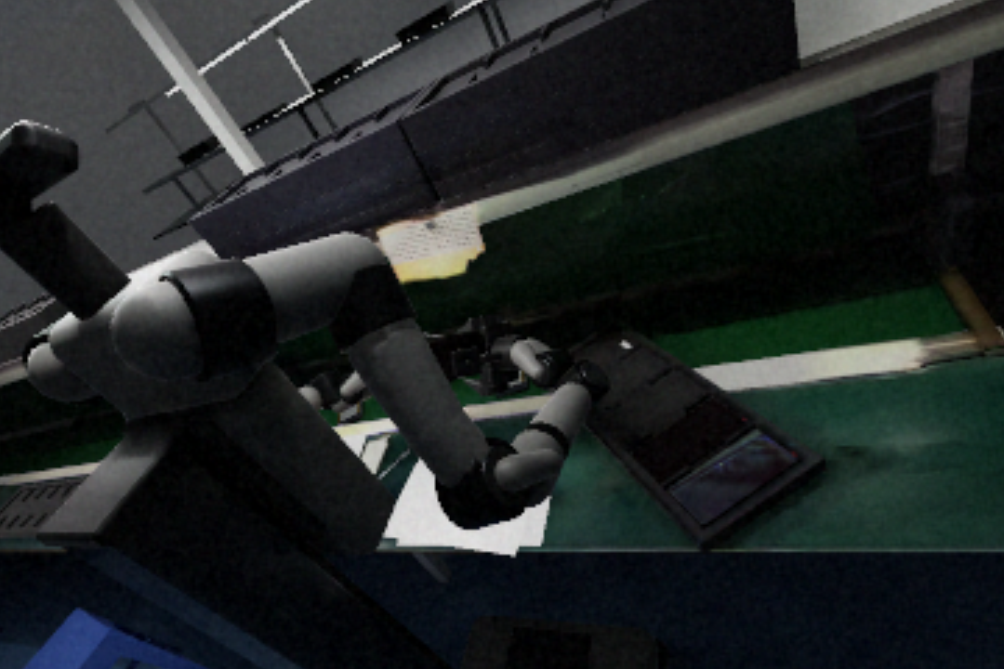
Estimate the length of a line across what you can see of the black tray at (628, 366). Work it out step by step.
Actual size ≈ 20.9 cm
Edge pixels: (630, 476), (719, 387)
Size in the image = √((719 - 630)² + (476 - 387)²) = 126 px
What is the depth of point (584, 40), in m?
0.639
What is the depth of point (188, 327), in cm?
40.6
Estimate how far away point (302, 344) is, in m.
1.659
